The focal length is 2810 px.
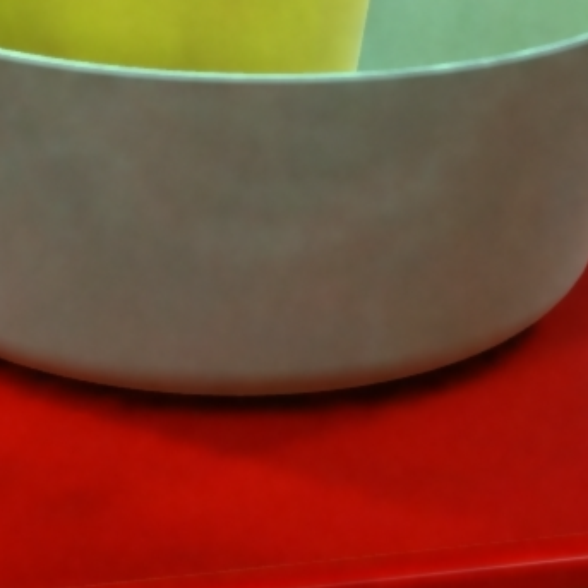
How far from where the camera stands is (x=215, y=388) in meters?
0.333

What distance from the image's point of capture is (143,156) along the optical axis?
311 millimetres

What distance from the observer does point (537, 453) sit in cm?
33.2

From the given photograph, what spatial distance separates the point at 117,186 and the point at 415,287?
0.038 m

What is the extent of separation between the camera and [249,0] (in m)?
0.335

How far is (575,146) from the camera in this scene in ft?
1.086

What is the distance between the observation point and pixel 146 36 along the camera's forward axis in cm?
33.3

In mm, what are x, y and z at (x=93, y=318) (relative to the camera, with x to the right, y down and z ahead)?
(-23, 3, 328)

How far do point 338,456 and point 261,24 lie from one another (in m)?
0.053

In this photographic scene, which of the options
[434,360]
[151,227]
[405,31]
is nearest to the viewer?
[151,227]

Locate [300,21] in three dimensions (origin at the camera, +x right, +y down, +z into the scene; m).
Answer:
(0.001, -0.033, 0.342)

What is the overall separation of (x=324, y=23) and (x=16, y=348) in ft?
0.181

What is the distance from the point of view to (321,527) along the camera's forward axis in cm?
31.4

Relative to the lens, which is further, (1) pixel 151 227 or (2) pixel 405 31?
(2) pixel 405 31

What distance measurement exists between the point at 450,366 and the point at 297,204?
0.046 metres

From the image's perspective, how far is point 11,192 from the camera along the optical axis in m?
0.320

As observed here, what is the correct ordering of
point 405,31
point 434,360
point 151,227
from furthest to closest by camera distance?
1. point 405,31
2. point 434,360
3. point 151,227

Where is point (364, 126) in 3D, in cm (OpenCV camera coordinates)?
(0.8, -1.9, 31.0)

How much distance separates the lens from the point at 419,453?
0.331 metres

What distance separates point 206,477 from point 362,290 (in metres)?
0.028

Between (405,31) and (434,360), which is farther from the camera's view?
(405,31)

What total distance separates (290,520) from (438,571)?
41 mm
